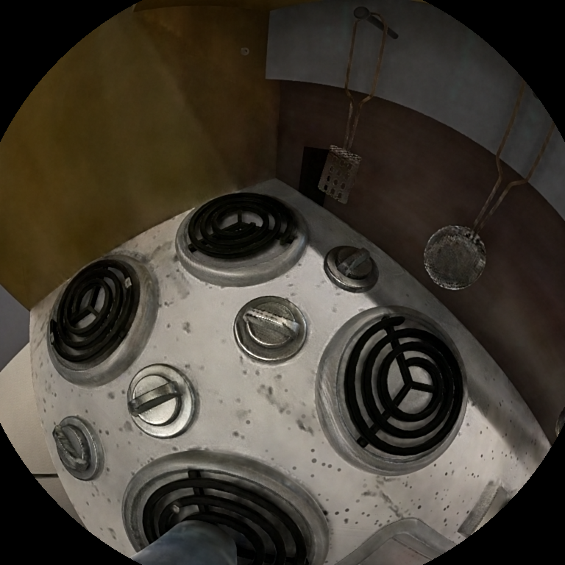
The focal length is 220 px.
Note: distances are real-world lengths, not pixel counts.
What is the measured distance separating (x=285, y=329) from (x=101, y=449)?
16.8 centimetres

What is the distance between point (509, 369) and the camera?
124mm

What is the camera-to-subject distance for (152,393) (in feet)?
0.332

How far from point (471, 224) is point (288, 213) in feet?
0.561

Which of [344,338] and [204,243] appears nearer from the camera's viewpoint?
[344,338]

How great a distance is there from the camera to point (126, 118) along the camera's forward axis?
11.7cm

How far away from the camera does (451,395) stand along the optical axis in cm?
10.9

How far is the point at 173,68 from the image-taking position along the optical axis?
10.7 centimetres

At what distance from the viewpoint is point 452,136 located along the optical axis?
0.099 metres

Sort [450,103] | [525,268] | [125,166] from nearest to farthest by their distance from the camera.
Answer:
[450,103]
[525,268]
[125,166]

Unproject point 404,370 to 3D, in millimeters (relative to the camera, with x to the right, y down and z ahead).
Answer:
(85, 62, 127)

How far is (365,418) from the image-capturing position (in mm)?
113

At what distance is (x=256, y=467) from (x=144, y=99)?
287 millimetres

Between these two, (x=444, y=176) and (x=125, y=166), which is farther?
(x=125, y=166)

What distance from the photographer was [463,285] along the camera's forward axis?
104 millimetres

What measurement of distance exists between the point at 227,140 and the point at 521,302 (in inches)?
13.17

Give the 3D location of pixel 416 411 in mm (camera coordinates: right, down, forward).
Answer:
(94, 91, 113)
